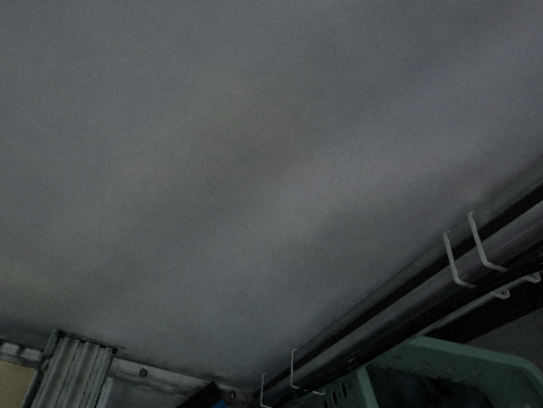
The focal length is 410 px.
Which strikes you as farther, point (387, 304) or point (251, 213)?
point (387, 304)

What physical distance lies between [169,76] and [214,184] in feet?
0.32

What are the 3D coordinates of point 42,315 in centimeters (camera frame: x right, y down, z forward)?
(-31.7, 15.4, 53.8)

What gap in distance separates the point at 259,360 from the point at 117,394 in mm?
203

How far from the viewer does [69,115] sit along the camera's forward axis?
0.28 m

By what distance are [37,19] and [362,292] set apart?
359 mm

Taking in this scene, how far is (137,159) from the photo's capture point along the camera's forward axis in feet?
1.00

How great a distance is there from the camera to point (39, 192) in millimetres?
341

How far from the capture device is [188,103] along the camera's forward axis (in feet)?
0.86

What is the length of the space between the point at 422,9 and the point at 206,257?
27.6cm

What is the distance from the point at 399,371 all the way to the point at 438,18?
0.53 m

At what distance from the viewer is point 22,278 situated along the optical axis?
46.2cm

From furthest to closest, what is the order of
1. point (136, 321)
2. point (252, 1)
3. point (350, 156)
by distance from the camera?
point (136, 321) > point (350, 156) > point (252, 1)

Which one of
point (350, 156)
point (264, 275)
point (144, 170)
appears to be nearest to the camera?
point (350, 156)

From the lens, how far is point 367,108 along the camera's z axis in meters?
0.26

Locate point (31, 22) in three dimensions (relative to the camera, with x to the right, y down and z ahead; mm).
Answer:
(-141, -106, 227)

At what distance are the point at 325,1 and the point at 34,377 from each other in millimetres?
571

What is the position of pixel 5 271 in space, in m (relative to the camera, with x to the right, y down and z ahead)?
(-0.313, 0.079, 0.453)

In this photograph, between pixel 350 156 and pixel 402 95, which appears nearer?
pixel 402 95

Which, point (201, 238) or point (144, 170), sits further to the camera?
point (201, 238)

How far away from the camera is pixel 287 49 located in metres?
0.23

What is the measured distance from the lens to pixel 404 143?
277 mm

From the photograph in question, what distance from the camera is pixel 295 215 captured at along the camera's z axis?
34.0 cm
